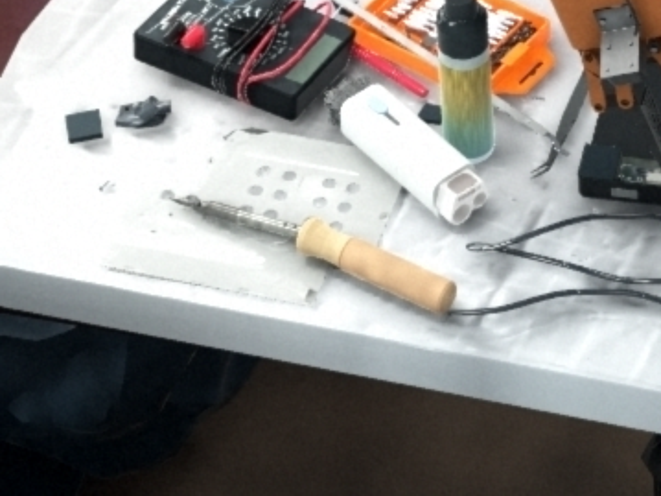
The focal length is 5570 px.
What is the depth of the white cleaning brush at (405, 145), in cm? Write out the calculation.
True size ≈ 4.3 cm
Opposite edges: (384, 170), (425, 123)
Size in the image = √((425 - 384)² + (170 - 123)²) = 62 px
Depth = focal length · true size / size in the image = 5570 · 4.3 / 62 = 386.3 cm
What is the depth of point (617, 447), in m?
4.630
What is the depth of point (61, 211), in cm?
380.7
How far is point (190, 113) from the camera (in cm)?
387.3
